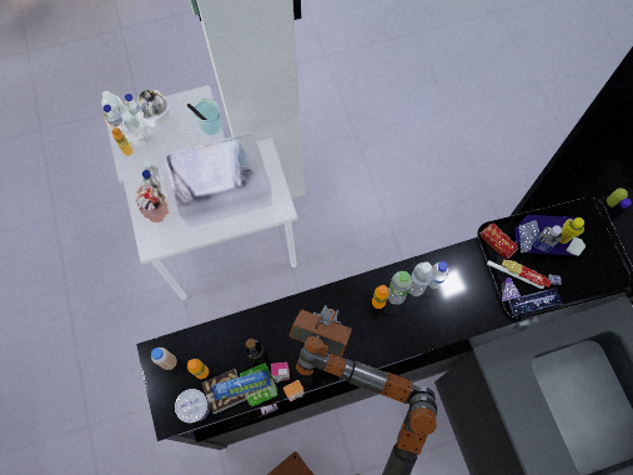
At what distance from the camera does the dark blue snack packet at (531, 300) appear? Answer: 2.00 m
At what distance from the camera does the black tray at (603, 274) appear? Answer: 2.05 m
At what distance from the camera does the red biscuit packet at (490, 231) appear? Answer: 2.05 m
At what distance from the camera does the dark purple container at (544, 220) appear? Answer: 2.08 m
